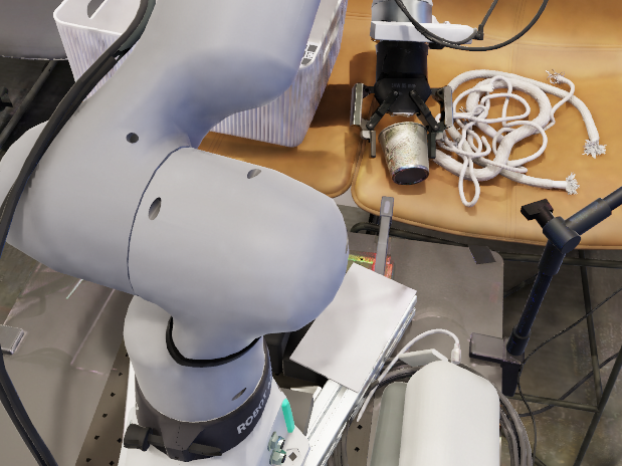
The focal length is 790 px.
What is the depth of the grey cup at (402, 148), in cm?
113.4
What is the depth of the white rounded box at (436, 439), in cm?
79.6
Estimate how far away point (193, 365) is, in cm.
57.5
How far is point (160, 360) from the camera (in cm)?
59.2
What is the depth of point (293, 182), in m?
0.53
